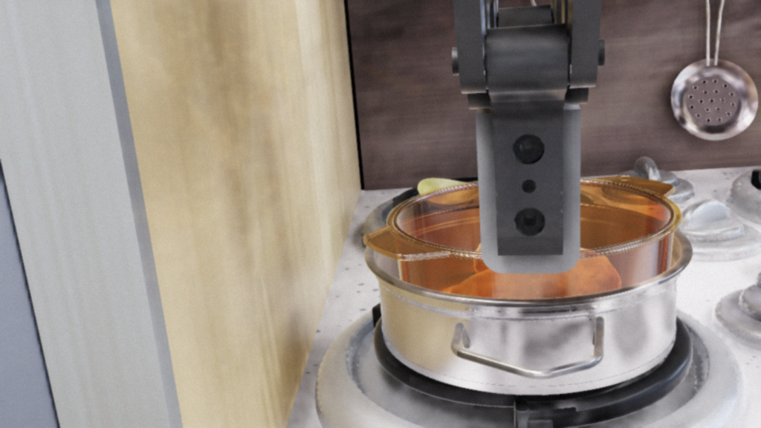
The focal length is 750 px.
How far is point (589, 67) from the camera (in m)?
0.130
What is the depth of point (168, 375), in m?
0.136
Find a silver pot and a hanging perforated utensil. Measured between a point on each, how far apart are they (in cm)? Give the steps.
Silver pot: at (646, 323), depth ~ 19.6 cm
Hanging perforated utensil: at (683, 114), depth ~ 47.0 cm
Gap in the image plane ~ 15.2 cm
Depth gap = 47.0 - 19.6 = 27.4 cm
Distance = sqrt(gap in the image plane**2 + depth gap**2) = sqrt(15.2**2 + 27.4**2) = 31.3 cm
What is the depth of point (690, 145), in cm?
49.3
